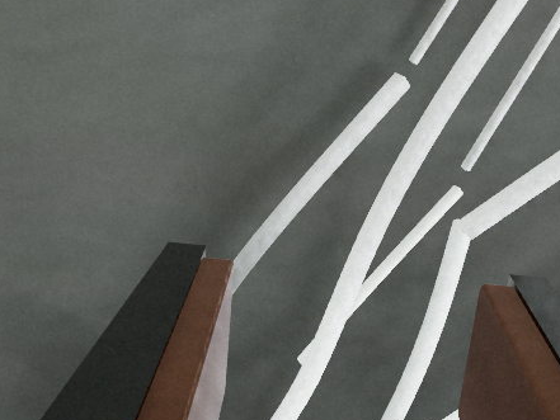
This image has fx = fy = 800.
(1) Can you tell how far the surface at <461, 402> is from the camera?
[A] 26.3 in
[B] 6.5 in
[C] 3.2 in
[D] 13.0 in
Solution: [C]
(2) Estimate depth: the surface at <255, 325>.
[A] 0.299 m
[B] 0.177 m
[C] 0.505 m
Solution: [B]
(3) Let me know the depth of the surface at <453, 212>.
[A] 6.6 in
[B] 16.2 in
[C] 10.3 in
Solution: [A]
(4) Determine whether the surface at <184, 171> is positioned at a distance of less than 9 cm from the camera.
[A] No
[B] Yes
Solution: [A]
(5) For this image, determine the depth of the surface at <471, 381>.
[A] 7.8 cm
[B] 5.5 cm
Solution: [A]
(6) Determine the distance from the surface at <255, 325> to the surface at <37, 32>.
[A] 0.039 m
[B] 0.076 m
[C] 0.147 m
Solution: [B]
